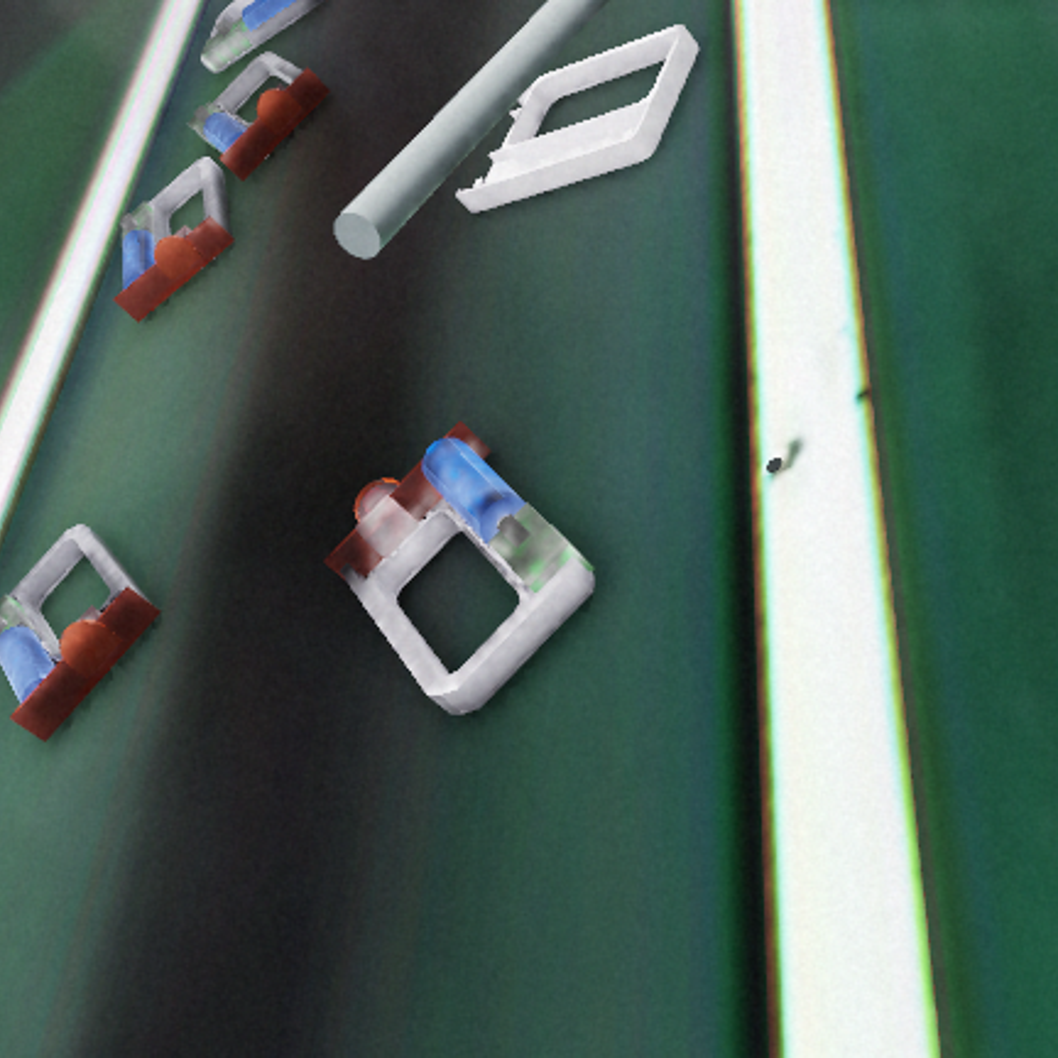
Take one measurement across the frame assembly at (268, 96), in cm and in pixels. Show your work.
Real size ≈ 6.3 cm
Edge pixels: (217, 148), (297, 68)
Size in the image = √((297 − 217)² + (148 − 68)²) = 113 px
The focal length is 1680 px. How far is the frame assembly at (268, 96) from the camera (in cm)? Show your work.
Distance from the camera = focal length × real size / size in the image = 1680 × 6.3 / 113 = 93.7 cm
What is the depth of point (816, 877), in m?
0.38
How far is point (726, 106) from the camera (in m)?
0.62
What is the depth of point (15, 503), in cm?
80.2
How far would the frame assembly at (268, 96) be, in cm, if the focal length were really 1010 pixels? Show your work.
Distance from the camera = focal length × real size / size in the image = 1010 × 6.3 / 113 = 56.3 cm
